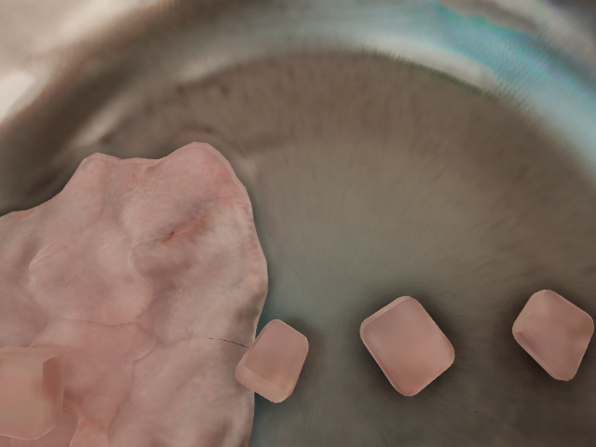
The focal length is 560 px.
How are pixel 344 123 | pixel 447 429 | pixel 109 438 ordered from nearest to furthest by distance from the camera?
1. pixel 109 438
2. pixel 447 429
3. pixel 344 123

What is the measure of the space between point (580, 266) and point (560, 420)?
38mm

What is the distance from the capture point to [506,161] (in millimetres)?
151

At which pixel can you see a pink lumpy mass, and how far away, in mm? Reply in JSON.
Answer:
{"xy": [100, 268], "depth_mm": 132}

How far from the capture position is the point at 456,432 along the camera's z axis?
0.135 m

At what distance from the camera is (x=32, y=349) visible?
11.5cm

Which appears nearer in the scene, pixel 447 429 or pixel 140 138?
pixel 447 429

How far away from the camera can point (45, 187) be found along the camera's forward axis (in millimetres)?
155

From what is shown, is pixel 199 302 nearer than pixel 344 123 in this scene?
Yes

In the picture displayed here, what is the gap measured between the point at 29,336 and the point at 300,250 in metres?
0.068

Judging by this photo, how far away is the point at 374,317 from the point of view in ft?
0.433

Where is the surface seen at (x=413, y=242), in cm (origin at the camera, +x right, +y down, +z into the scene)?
(3.0, 0.5, 14.7)

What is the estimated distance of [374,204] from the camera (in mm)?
150

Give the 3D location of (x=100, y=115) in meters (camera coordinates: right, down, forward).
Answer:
(-0.056, -0.031, 0.159)

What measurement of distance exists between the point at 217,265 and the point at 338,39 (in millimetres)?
75

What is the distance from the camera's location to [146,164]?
0.152 m

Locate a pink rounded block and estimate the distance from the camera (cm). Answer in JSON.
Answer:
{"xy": [413, 344], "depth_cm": 12.9}

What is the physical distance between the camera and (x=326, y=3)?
0.525 feet
